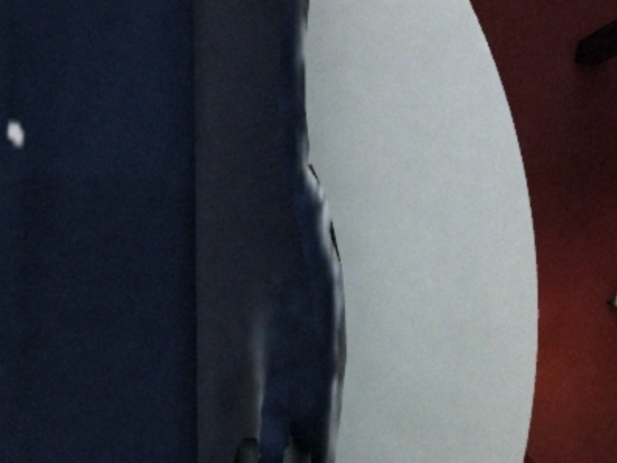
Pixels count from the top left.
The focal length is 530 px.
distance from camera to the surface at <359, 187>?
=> About 28.2cm from the camera.
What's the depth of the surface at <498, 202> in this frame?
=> The surface at <498, 202> sits about 28.2cm away.
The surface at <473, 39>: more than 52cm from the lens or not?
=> nope
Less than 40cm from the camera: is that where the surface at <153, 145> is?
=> yep
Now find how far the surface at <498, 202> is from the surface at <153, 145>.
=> Somewhere around 17.8cm.
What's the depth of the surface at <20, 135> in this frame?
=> Somewhere near 27.3cm.
